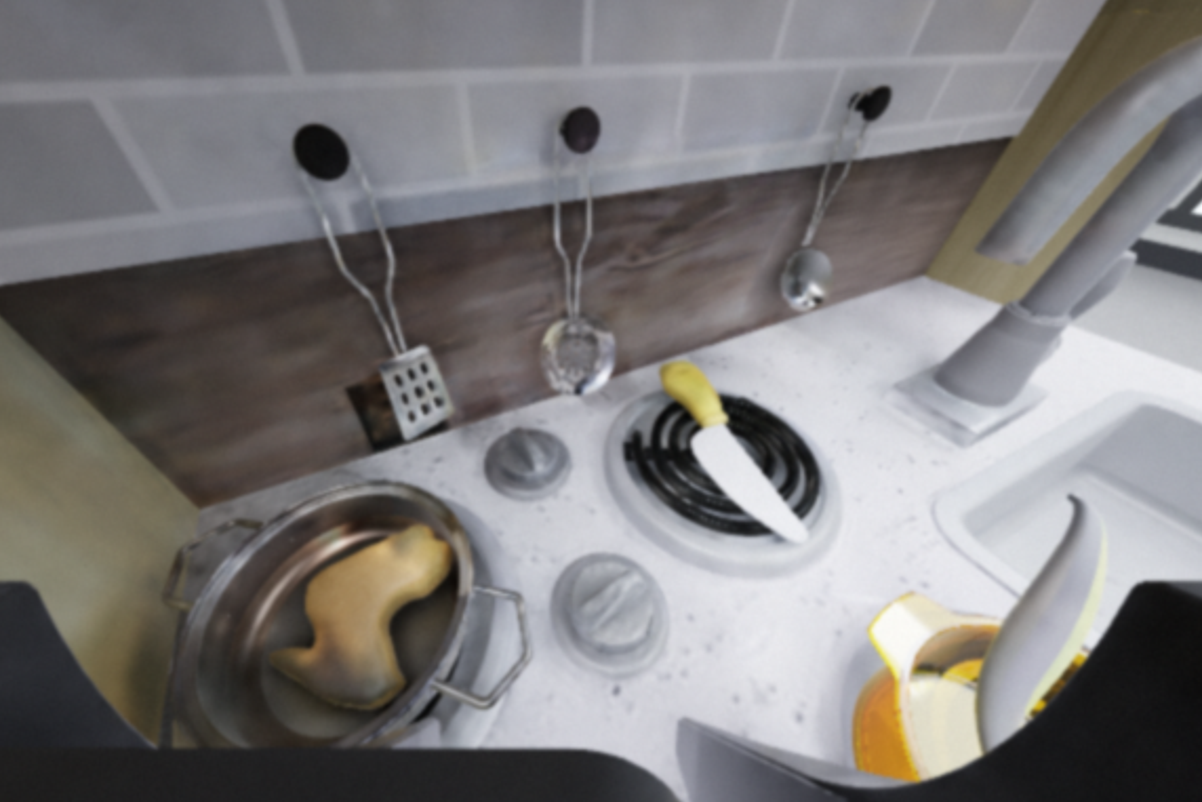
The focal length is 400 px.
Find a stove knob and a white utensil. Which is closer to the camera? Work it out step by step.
Stove knob: at (605, 617), depth ≈ 16.9 cm
White utensil: at (727, 474), depth ≈ 21.5 cm
Depths: 16.9 < 21.5
Closer to the camera: stove knob
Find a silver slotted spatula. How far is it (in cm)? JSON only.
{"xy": [390, 369], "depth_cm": 20.7}
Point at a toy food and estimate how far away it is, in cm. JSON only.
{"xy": [388, 577], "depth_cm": 15.7}
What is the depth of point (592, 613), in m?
0.165
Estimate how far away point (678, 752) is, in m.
0.107
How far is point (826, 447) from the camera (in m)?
0.258
